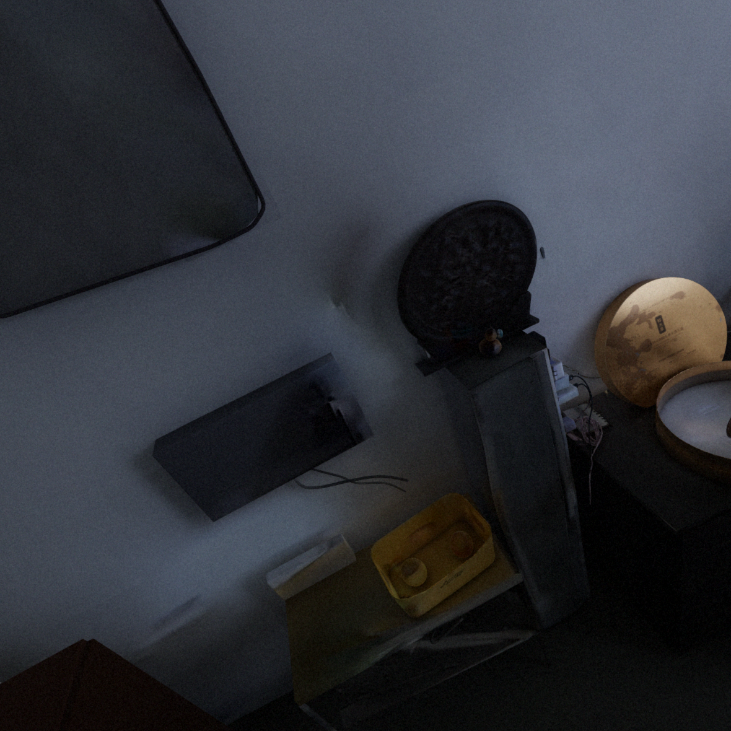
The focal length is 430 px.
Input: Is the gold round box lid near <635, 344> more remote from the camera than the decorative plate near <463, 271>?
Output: Yes.
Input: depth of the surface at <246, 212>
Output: Approximately 817 mm.
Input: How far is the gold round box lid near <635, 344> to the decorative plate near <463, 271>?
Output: Around 556 mm, point to point.
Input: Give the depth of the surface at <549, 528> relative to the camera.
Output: Maybe 1181 mm.
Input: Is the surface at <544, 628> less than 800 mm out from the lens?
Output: No.
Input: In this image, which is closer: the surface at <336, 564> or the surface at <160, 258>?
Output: The surface at <160, 258>.
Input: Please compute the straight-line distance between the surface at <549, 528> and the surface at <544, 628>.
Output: It comes to 474 mm.
